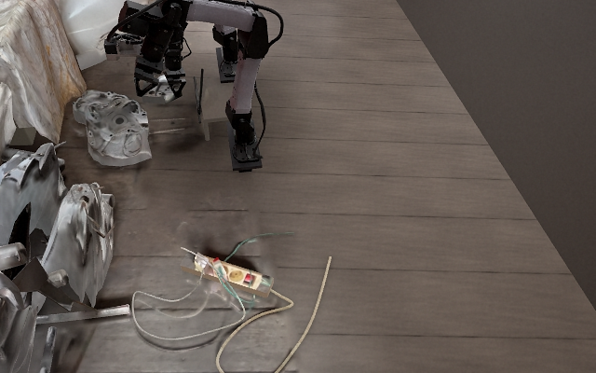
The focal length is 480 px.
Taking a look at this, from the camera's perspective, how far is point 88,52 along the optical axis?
1.88 metres

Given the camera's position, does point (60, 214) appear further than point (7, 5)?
No

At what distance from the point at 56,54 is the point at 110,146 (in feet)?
1.33

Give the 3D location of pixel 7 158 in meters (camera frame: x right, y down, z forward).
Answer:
(-0.955, -0.093, 1.572)

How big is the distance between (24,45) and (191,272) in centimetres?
90.4

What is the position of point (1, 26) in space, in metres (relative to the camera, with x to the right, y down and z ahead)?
(-0.928, -0.500, 1.495)

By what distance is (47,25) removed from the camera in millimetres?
1639

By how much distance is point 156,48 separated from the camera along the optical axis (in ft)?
3.96

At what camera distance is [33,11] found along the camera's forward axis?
1578 millimetres

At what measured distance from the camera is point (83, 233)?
4.040 ft

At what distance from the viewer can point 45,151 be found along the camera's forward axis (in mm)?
1297

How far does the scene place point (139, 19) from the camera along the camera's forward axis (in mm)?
1139

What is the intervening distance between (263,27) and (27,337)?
0.90 meters

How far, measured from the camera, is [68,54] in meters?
1.77

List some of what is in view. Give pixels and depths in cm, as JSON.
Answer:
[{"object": "grey crankcase", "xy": [110, 124], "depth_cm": 168.7}, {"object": "cream power strip", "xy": [248, 283], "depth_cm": 134.8}]

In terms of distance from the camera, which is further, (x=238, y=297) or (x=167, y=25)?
(x=238, y=297)

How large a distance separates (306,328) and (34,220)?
0.81 meters

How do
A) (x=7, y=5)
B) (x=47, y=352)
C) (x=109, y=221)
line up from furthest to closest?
1. (x=7, y=5)
2. (x=109, y=221)
3. (x=47, y=352)
